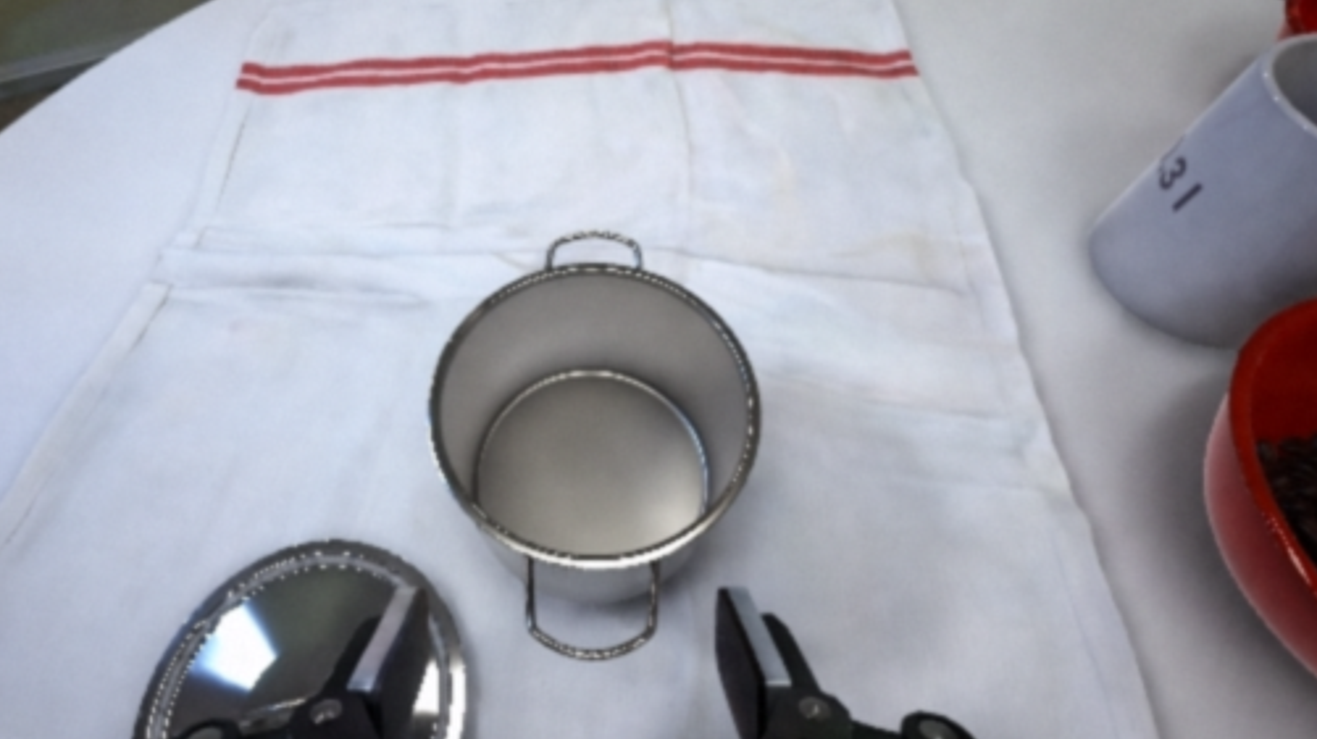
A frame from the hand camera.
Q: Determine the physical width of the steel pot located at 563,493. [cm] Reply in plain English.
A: I'd say 9.5cm.
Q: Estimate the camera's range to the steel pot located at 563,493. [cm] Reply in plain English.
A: 24.1cm.
